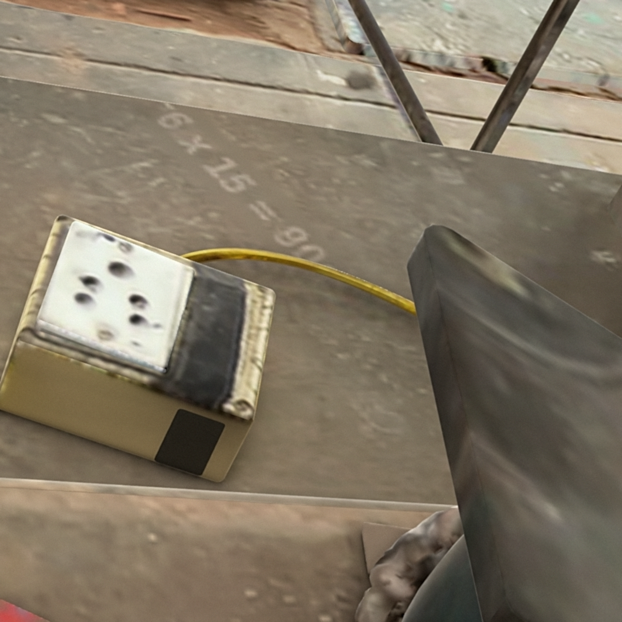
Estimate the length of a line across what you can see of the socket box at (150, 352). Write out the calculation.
Real span ≈ 8.8 cm
Edge pixels: (23, 309), (259, 389)
Span in pixels = √((259 - 23)² + (389 - 309)²) = 249 px
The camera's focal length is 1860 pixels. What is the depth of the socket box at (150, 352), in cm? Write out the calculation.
Distance from the camera = focal length × real span / span in pixels = 1860 × 8.8 / 249 = 65.7 cm
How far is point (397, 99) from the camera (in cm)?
113.6
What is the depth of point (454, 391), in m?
0.309
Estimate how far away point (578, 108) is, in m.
1.199
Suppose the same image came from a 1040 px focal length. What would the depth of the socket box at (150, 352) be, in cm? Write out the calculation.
Distance from the camera = focal length × real span / span in pixels = 1040 × 8.8 / 249 = 36.8 cm
